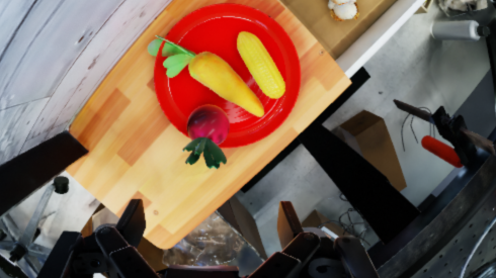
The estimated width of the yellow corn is 3 centimetres.
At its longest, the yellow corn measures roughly 9 centimetres.
